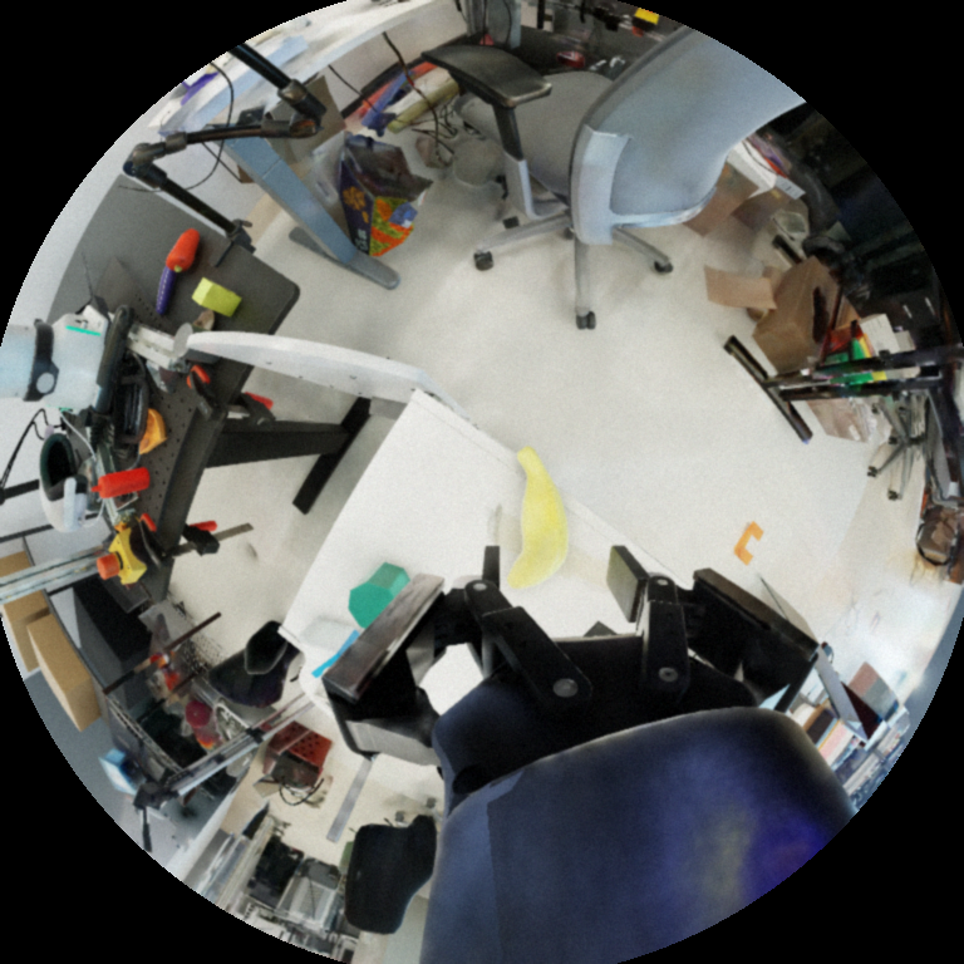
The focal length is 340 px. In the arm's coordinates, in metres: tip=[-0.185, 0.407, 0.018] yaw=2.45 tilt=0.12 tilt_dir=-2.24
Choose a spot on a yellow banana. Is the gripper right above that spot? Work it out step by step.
Yellow banana: pixel (551, 545)
Where the gripper would land: (543, 534)
Offset right in the image ~ 0.006 m
Offset up in the image ~ -0.007 m
Image right, in the arm's axes = (cos(yaw), sin(yaw)) = (cos(2.45), sin(2.45)) = (-0.770, 0.638)
Image up, in the arm's axes = (-sin(yaw), cos(yaw)) = (-0.638, -0.770)
Move = offset right * image right + offset up * image up = 0.006 * (-0.770, 0.638) + (-0.007) * (-0.638, -0.770) = (0.000, 0.009) m
Target = tip + move = (-0.185, 0.407) + (0.000, 0.009) = (-0.185, 0.416) m
Length of the move = sqrt(0.000**2 + 0.009**2) = 0.009 m
Lined up (within 0.02 m)? 0.009 < 0.02, so yes
